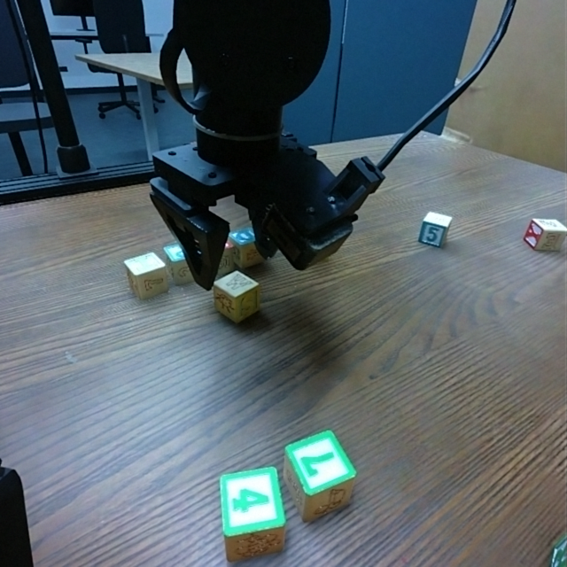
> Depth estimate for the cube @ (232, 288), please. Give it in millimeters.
Estimated at 337 mm.
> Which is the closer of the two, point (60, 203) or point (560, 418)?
Going with point (560, 418).
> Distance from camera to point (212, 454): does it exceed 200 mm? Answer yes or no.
yes
